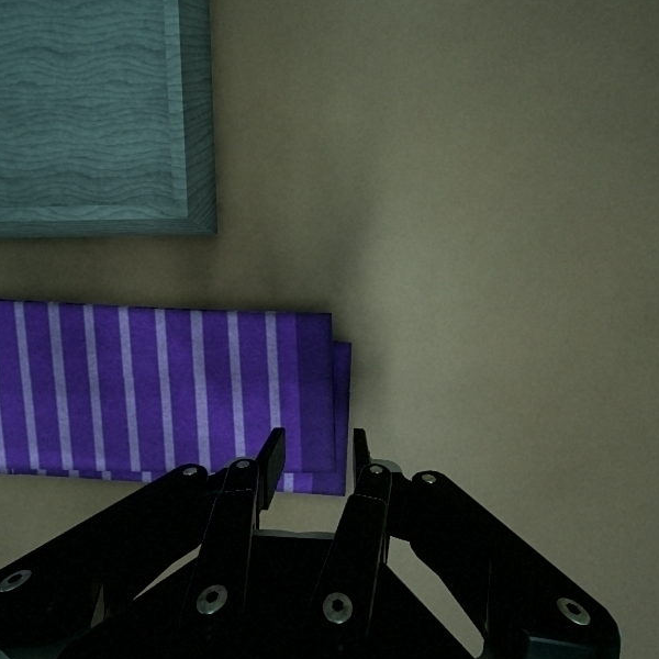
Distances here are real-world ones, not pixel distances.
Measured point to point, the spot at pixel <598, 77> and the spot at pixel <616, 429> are 230mm apart.
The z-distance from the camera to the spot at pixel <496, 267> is 196mm.
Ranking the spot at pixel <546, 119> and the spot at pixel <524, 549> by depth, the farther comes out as the spot at pixel <546, 119>.
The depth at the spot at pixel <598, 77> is 183mm.
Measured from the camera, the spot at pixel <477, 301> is 198mm away.
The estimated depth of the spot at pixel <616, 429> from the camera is 201mm.
